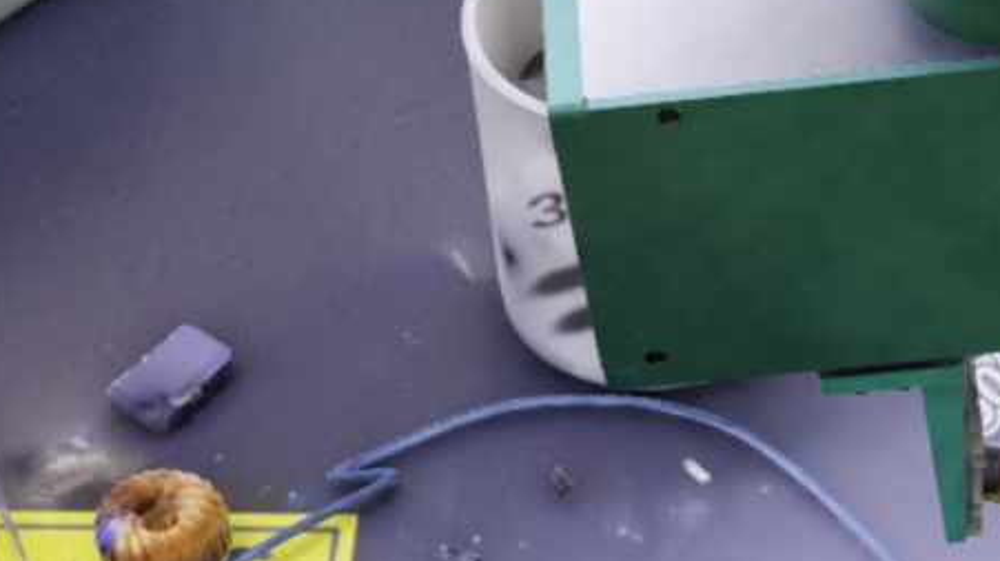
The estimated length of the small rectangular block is 3.0 cm.
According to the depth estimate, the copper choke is 77.6 cm from the camera.
